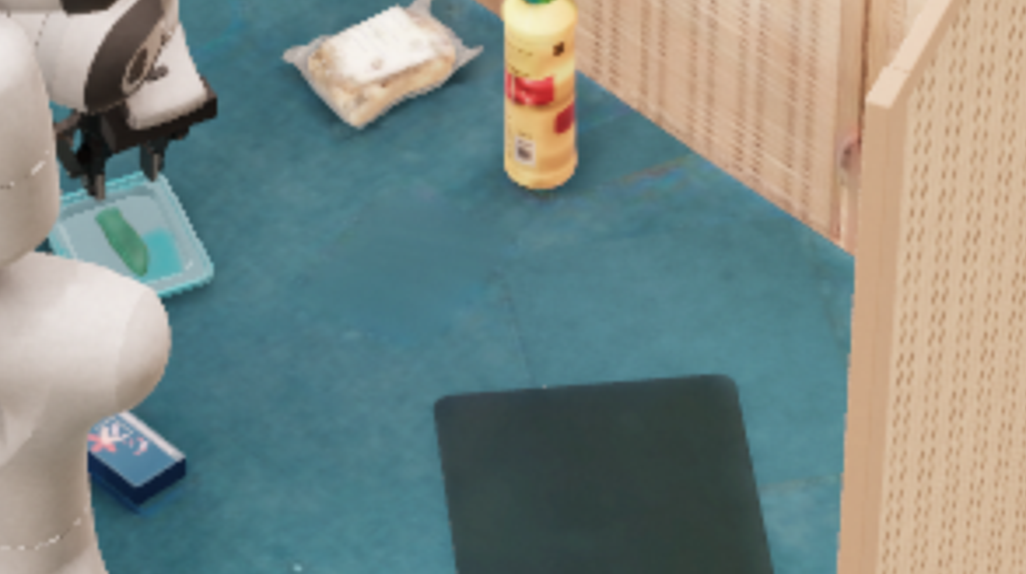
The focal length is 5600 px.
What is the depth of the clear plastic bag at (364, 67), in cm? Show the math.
Real size ≈ 12.9 cm
Edges: (315, 93), (444, 26)
Size in the image = √((444 − 315)² + (93 − 26)²) = 145 px
Depth = focal length × real size ÷ size in the image = 5600 × 12.9 ÷ 145 = 498.2 cm
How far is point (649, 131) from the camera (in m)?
4.781
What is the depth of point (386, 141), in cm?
475.8
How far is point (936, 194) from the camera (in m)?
3.641
